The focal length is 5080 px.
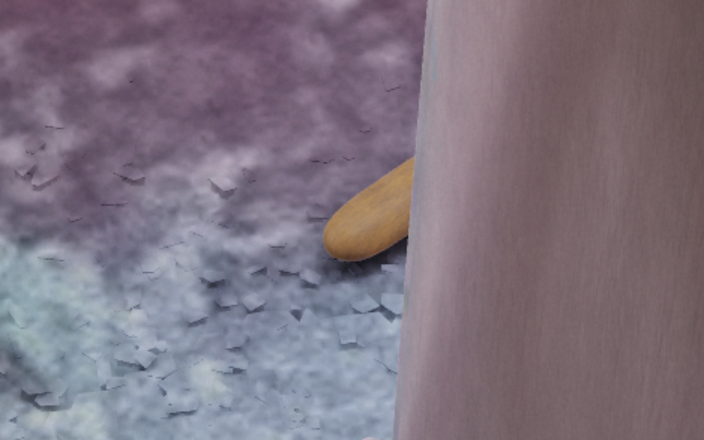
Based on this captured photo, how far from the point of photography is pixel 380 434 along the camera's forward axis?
2.226 m

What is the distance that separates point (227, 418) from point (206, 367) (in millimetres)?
30

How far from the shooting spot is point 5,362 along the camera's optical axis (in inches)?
88.42

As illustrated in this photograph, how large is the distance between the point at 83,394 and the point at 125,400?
0.019 m

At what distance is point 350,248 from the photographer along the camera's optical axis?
7.440 feet

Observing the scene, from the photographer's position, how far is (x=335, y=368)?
2.249 meters

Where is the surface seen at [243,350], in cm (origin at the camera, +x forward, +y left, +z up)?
(225.4, 4.8, -5.8)

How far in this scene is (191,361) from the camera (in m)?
2.248

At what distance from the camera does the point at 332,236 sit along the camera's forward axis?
227.0 cm

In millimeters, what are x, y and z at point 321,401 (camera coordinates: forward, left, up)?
(2237, 13, -80)

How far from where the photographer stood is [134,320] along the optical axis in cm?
226.3

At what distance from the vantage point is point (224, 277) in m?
2.278

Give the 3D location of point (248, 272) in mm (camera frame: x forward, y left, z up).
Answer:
(2283, 47, -24)

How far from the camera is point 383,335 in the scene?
226.2cm
